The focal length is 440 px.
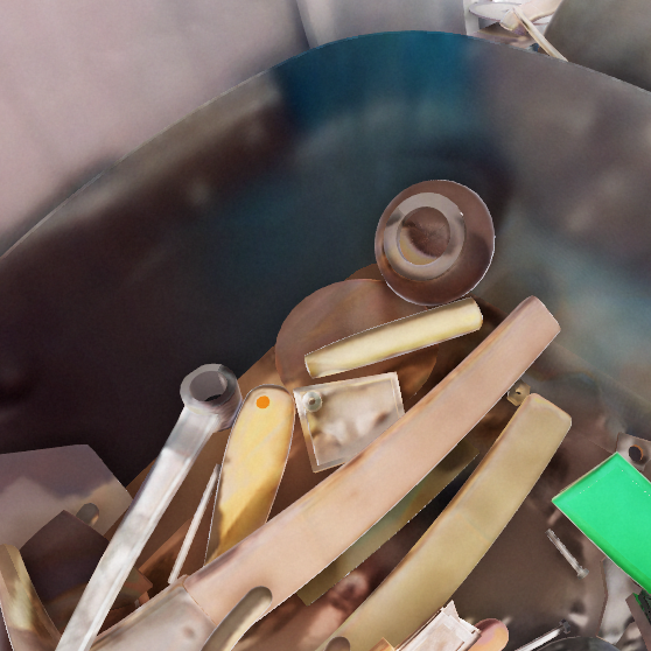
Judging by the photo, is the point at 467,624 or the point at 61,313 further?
the point at 61,313

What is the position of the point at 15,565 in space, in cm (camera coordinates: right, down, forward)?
(-13.8, 10.5, 14.1)

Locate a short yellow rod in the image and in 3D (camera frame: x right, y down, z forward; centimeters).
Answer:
[316,364], at (-0.4, 1.9, 21.1)

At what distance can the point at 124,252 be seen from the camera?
0.161m

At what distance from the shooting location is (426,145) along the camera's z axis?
0.217m

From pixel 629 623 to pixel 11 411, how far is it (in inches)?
10.91

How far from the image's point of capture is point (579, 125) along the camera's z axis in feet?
0.495

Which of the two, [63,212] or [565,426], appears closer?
[63,212]

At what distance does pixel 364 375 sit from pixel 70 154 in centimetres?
17.6

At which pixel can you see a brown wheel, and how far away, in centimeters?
(441, 267), 21.5 centimeters

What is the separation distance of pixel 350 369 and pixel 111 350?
114 millimetres

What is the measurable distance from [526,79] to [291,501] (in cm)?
21.8

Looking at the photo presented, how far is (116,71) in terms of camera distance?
15.8 cm

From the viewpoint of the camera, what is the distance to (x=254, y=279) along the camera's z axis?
224 millimetres

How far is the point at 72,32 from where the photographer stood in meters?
0.132

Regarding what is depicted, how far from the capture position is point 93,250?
0.492 ft

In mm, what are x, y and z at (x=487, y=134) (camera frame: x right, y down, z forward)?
(78, -92, 189)

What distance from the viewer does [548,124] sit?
0.161 meters

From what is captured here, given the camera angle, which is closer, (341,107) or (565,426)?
(565,426)
